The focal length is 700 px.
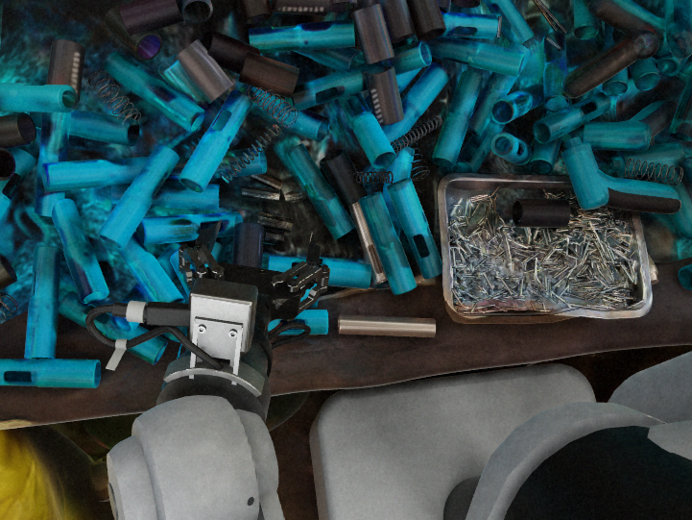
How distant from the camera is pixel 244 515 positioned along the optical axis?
0.407 metres

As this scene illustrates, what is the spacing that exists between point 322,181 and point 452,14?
249 millimetres

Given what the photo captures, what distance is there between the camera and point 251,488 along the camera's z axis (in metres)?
0.407

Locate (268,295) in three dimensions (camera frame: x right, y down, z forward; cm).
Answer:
(-6.4, 2.9, 57.6)

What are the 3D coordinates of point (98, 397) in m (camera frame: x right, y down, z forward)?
(-0.268, 0.149, 0.758)

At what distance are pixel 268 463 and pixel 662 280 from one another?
24.96 inches

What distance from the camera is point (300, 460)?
133.6cm

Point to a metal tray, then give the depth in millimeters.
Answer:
(637, 232), 850 millimeters

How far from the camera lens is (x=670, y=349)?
59.23 inches

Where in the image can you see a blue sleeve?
(52, 373)

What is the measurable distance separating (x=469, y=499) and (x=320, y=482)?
0.936ft

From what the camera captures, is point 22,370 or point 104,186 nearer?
point 22,370

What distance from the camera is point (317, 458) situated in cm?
116.9

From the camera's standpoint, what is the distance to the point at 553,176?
85.6cm

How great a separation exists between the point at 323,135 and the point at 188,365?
426mm

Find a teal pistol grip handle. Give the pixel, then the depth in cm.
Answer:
(591, 189), 82.2 cm

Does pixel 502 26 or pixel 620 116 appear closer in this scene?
pixel 502 26

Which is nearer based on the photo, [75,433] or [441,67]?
[441,67]

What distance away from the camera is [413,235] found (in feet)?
2.637

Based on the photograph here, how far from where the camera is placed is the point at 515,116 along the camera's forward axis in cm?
82.9
